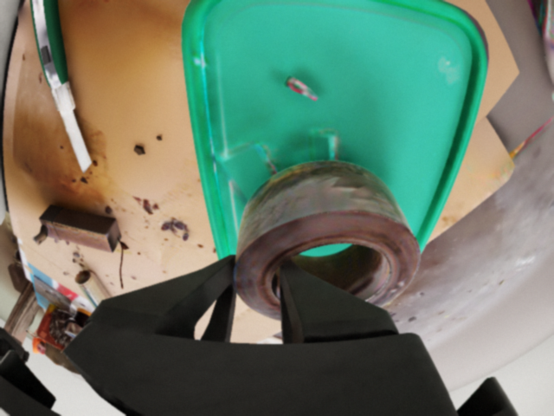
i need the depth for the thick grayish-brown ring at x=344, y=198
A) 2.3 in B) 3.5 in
B
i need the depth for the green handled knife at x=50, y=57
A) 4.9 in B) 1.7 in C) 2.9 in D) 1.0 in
A
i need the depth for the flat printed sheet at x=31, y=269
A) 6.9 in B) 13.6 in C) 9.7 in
B
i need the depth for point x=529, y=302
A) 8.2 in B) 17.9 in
B
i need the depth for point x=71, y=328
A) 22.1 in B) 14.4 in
B
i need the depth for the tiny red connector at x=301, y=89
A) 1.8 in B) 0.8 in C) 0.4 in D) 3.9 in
D
